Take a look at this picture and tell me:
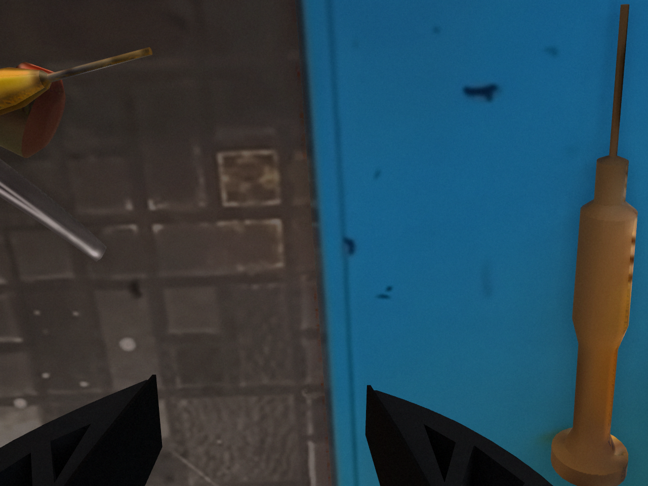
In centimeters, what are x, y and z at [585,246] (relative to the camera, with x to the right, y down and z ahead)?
(6.5, 0.1, 18.5)

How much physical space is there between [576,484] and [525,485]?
120mm

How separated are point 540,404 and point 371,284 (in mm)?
65

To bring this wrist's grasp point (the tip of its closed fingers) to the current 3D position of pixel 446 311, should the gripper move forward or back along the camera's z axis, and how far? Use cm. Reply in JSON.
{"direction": "forward", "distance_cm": 6.9}

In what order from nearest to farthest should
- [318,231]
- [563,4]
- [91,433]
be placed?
[91,433], [563,4], [318,231]

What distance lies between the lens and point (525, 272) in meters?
0.200

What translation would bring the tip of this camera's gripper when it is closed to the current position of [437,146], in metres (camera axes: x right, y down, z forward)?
(0.039, -0.054, 0.048)

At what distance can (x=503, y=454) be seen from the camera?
110 millimetres

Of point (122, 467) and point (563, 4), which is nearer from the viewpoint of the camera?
point (122, 467)

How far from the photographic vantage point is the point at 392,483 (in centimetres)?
12.0

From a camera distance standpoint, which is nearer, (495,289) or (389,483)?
(389,483)

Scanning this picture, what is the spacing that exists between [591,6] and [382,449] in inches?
4.36

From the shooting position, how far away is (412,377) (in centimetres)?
21.5

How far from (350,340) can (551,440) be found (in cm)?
7.1

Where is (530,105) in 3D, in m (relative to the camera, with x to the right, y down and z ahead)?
(0.049, -0.033, 0.179)

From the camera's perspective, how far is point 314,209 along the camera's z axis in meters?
0.191

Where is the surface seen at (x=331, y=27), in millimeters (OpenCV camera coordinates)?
(2, -49, 171)

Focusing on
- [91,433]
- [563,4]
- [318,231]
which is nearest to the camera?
[91,433]

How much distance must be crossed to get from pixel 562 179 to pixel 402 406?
8.8 cm

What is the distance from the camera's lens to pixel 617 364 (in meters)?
0.213

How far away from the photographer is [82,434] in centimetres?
11.6

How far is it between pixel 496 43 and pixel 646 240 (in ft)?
0.221

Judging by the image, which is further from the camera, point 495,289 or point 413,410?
point 495,289

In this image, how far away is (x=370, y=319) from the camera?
0.206 m

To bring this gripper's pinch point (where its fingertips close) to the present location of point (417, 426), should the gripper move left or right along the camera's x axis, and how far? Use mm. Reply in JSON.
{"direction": "right", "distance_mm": 26}

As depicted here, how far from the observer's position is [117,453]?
0.383ft

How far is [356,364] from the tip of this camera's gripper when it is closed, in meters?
0.079
